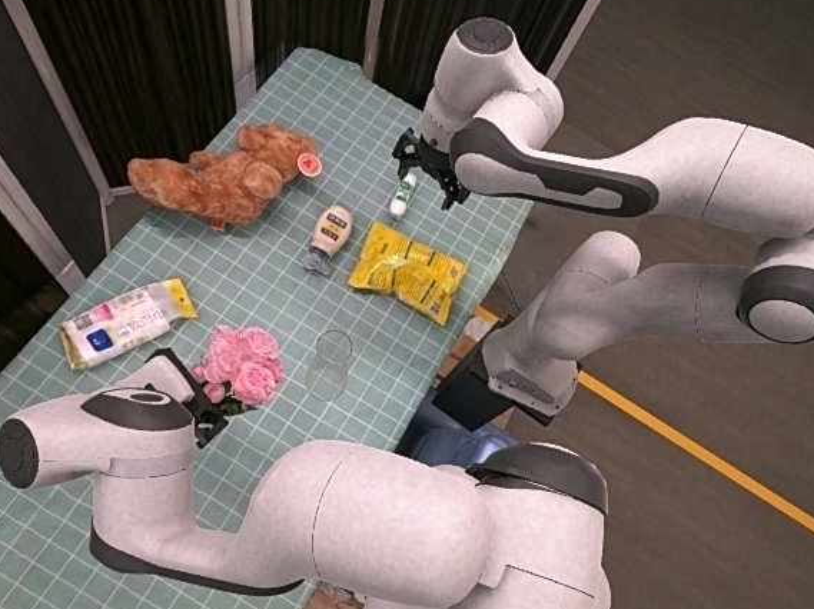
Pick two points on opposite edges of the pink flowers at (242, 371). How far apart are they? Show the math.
Physical size ≈ 10.8 cm
Edge pixels: (208, 351), (275, 391)
Size in pixels = √((275 − 208)² + (391 − 351)²) = 78 px
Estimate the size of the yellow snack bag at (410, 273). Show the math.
Physical size ≈ 23.5 cm
Edge pixels: (360, 252), (456, 294)
Size in pixels = √((456 − 360)² + (294 − 252)²) = 105 px
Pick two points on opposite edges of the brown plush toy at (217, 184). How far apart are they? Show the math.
Physical size ≈ 36.8 cm
Edge pixels: (153, 204), (317, 153)
Size in pixels = √((317 − 153)² + (204 − 153)²) = 172 px
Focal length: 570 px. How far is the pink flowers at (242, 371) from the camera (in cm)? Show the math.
Depth = focal length × physical size ÷ size in pixels = 570 × 10.8 ÷ 78 = 78.9 cm
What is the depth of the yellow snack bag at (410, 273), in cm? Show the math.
Depth = focal length × physical size ÷ size in pixels = 570 × 23.5 ÷ 105 = 127.6 cm
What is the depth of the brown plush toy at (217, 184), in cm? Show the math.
Depth = focal length × physical size ÷ size in pixels = 570 × 36.8 ÷ 172 = 122.0 cm
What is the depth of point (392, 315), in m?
1.270
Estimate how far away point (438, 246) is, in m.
1.350
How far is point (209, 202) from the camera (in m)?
1.166
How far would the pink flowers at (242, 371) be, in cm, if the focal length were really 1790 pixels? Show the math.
Depth = focal length × physical size ÷ size in pixels = 1790 × 10.8 ÷ 78 = 247.8 cm
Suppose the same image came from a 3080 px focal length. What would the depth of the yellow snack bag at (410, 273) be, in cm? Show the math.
Depth = focal length × physical size ÷ size in pixels = 3080 × 23.5 ÷ 105 = 689.3 cm
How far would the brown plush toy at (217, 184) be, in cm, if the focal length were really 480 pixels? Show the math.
Depth = focal length × physical size ÷ size in pixels = 480 × 36.8 ÷ 172 = 102.7 cm
